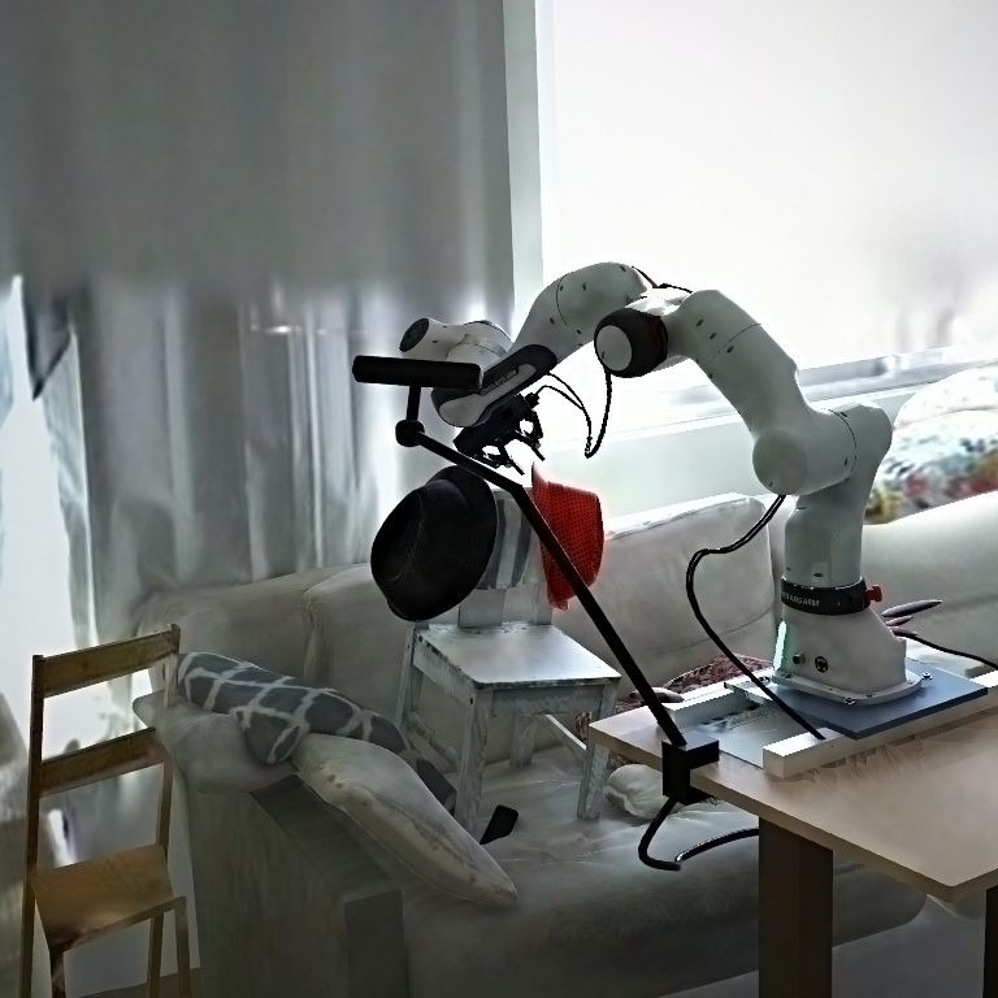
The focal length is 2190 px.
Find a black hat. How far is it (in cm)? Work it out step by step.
Location: (434, 562)
Edges: (385, 597), (492, 490)
Apparent size = √((492 − 385)² + (597 − 490)²) = 151 px
Real size ≈ 25.4 cm
Depth = focal length × real size / apparent size = 2190 × 25.4 / 151 = 368.4 cm
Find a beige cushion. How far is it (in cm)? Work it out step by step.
Location: (358, 773)
Edges: (307, 734), (514, 902)
Apparent size = √((514 − 307)² + (902 − 734)²) = 267 px
Real size ≈ 41.6 cm
Depth = focal length × real size / apparent size = 2190 × 41.6 / 267 = 341.2 cm
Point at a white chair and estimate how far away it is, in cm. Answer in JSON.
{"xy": [532, 678], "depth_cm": 354.0}
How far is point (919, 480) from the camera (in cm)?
411.3
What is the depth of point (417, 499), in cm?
362.6
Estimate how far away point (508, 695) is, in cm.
353.2
